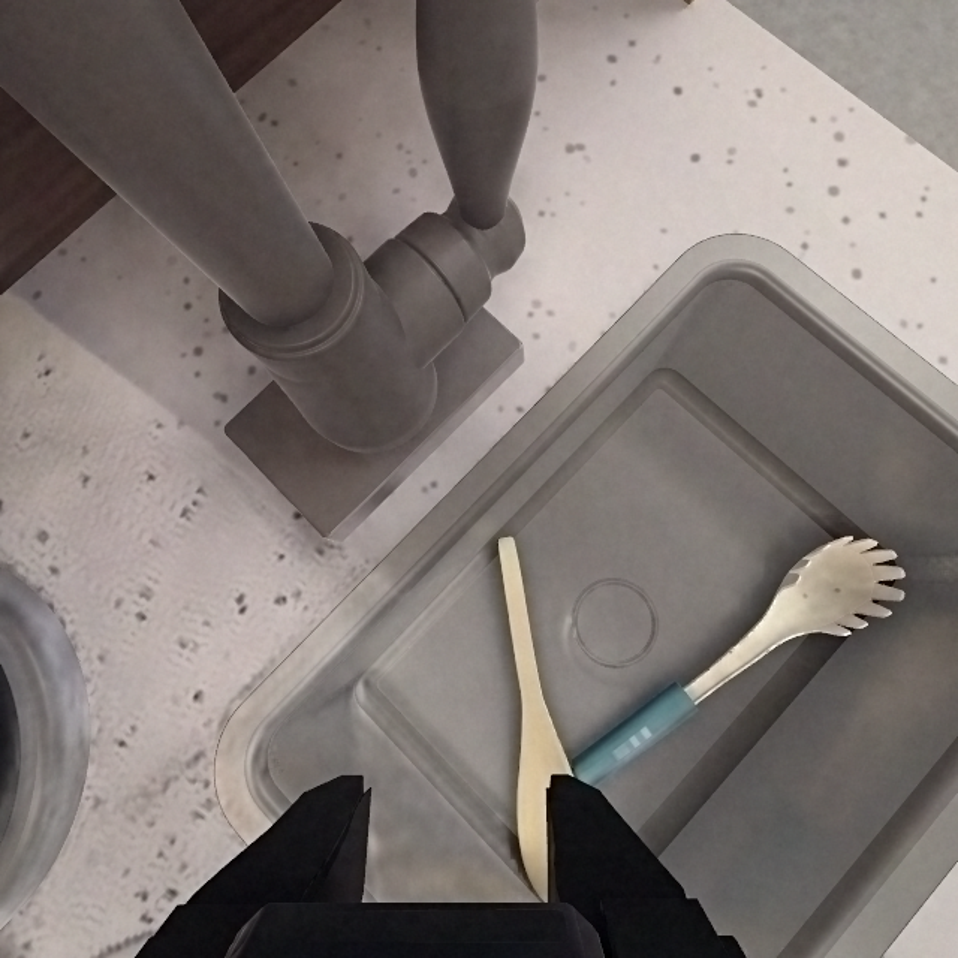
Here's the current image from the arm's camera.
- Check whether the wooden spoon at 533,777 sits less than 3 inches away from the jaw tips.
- no
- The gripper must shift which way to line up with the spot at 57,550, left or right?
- left
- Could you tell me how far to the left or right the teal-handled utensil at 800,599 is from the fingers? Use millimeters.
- right by 153 millimeters
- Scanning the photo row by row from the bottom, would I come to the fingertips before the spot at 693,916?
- no
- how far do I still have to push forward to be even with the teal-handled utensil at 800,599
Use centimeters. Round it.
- 11 centimeters
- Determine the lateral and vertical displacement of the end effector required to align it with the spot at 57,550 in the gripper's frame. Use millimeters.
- left by 141 millimeters; up by 50 millimeters
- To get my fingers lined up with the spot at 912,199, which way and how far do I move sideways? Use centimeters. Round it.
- right by 16 centimeters
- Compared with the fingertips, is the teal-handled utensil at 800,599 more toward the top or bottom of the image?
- top
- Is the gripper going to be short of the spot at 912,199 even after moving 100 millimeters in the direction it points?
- no
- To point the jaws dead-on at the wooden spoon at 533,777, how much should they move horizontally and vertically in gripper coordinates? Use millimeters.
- right by 29 millimeters; down by 54 millimeters
